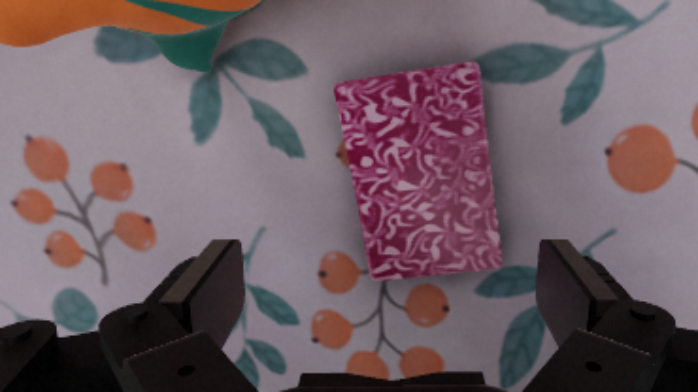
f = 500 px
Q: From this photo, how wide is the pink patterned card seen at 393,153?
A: Approximately 5.7 cm.
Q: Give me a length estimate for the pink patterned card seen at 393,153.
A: Approximately 8.6 cm.
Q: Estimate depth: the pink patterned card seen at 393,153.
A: Approximately 20.5 cm.
